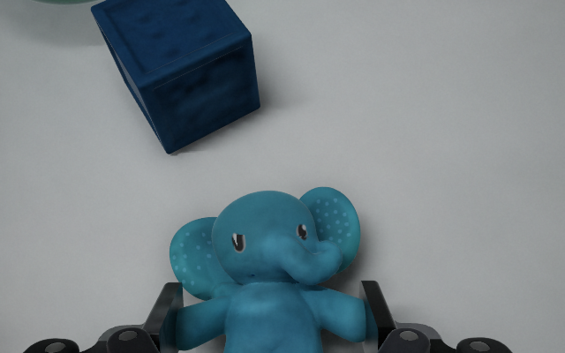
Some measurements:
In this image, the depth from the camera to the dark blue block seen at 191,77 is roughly 23.0 centimeters.
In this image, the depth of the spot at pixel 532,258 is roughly 23.3 centimeters.
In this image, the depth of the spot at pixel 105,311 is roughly 22.8 centimeters.
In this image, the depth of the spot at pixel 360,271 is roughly 23.2 centimeters.
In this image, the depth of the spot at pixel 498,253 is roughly 23.4 centimeters.
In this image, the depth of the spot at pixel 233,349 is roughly 18.4 centimeters.
